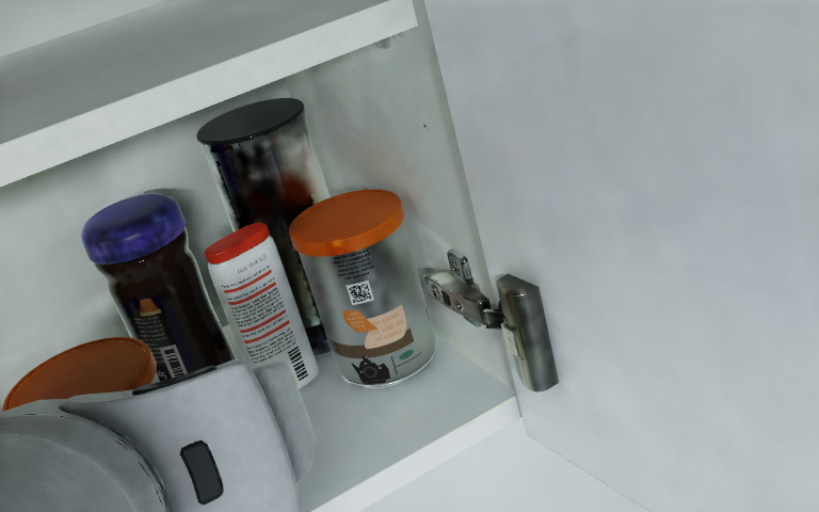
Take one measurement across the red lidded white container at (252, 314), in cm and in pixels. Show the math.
Real size ≈ 4.8 cm
Endpoints: (228, 323), (294, 299)
Size in the image = sqrt((294 - 228)^2 + (323 - 299)^2) = 70 px
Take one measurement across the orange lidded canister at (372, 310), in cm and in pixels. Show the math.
Real size ≈ 7.1 cm
Endpoints: (323, 326), (424, 295)
Size in the image = sqrt((424 - 323)^2 + (326 - 295)^2) = 106 px
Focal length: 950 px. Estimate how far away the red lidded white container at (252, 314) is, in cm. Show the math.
Depth = focal length * real size / size in the image = 950 * 4.8 / 70 = 65.1 cm
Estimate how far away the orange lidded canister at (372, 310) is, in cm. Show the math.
Depth = focal length * real size / size in the image = 950 * 7.1 / 106 = 63.6 cm
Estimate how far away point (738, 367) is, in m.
0.41
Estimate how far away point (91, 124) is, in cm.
44.3
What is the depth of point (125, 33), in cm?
60.3
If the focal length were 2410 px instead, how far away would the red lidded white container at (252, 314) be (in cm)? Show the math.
Depth = focal length * real size / size in the image = 2410 * 4.8 / 70 = 165.3 cm
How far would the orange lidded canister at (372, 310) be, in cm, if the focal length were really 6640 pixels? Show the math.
Depth = focal length * real size / size in the image = 6640 * 7.1 / 106 = 444.8 cm
